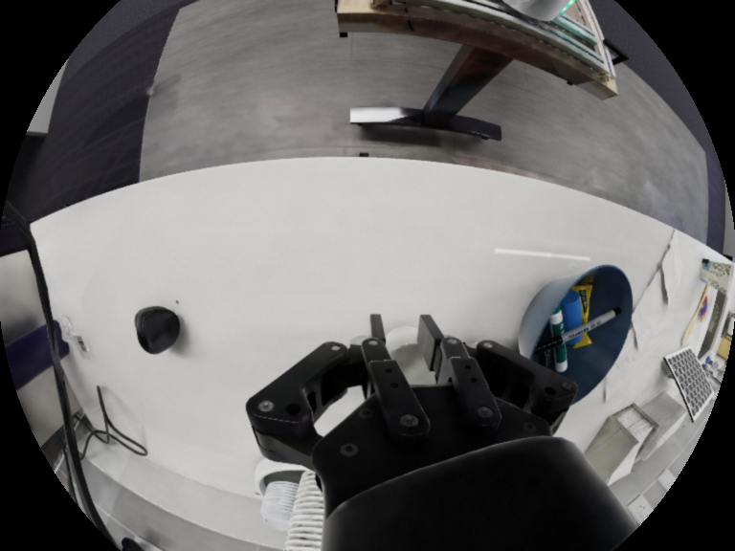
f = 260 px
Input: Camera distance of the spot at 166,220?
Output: 0.218 m, roughly.
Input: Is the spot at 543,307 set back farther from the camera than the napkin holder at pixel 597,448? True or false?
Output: false
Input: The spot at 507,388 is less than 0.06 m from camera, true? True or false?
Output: false
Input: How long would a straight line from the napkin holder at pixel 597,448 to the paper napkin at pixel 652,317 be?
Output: Around 0.328 m, point to point.
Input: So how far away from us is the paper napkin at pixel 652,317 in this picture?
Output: Maybe 0.258 m.
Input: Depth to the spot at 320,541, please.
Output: About 0.167 m.
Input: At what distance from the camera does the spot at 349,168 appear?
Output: 0.213 m or so.
